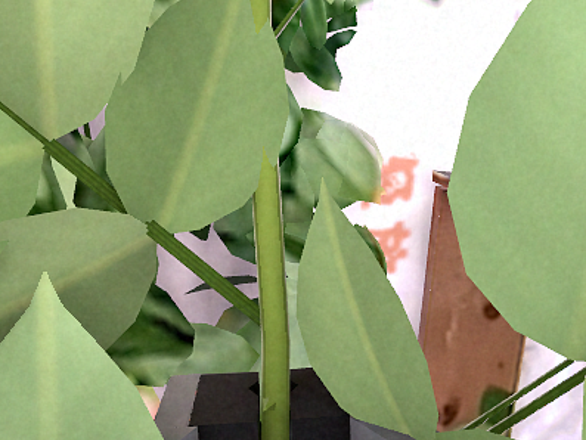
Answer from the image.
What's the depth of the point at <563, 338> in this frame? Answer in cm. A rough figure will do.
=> 5 centimeters.
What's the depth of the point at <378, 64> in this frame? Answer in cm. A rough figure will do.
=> 34 centimeters.
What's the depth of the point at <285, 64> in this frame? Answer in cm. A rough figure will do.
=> 31 centimeters.
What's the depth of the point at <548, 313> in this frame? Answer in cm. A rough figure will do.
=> 5 centimeters.
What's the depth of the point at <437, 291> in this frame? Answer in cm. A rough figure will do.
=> 37 centimeters.
